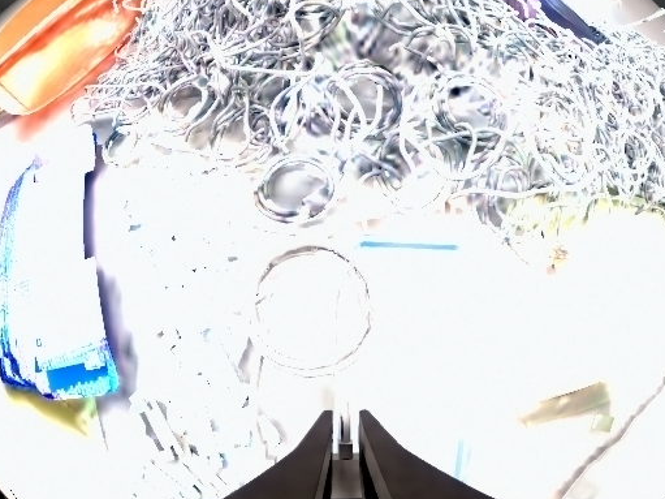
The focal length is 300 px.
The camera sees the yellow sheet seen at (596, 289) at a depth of 16 cm.
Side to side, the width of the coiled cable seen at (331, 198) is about 5 cm.
